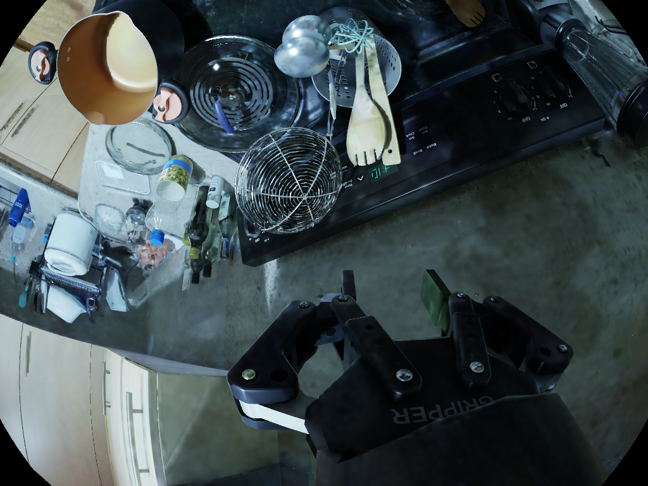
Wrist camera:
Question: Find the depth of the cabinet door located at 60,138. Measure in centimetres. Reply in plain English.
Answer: The camera is 68cm from the cabinet door located at 60,138.

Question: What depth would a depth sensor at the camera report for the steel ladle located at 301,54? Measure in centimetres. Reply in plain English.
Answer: It's roughly 22cm from the lens.

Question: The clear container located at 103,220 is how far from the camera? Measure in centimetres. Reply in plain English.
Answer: I'd say 79cm.

